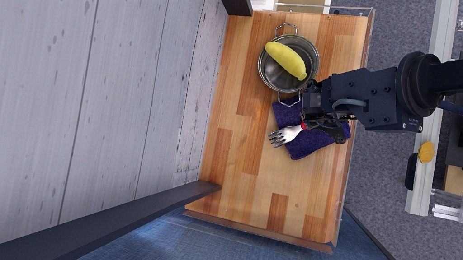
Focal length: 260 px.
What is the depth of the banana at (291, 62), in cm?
44.2
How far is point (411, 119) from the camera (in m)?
0.196
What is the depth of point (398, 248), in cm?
92.8
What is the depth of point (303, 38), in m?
0.435
